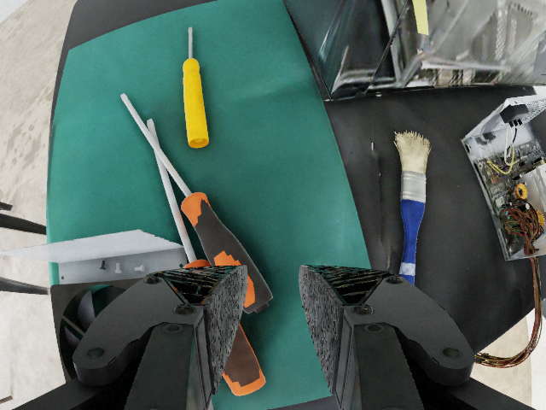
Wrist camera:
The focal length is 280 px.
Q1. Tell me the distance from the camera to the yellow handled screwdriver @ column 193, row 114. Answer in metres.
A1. 0.237

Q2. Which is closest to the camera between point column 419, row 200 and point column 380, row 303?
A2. point column 380, row 303

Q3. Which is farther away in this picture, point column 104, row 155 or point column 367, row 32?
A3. point column 104, row 155

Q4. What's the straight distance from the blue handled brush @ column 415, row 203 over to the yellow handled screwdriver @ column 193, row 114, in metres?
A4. 0.212

